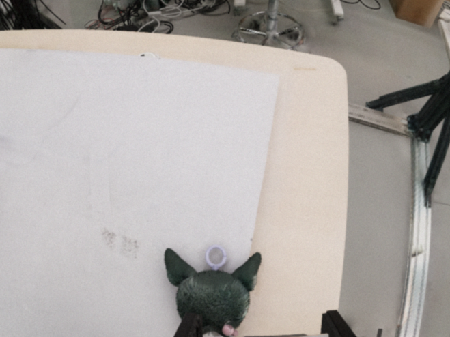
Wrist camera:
The z-distance from the camera to point [57, 267] is 27.8 cm.
Only counting the approach direction, point [193, 106] is forward of the fingertip plane by 23.5 cm.
Seen from the wrist camera, point [193, 106] is offset from the fingertips by 8.4 cm left.
In this image, point [57, 267] sits on the gripper's left.
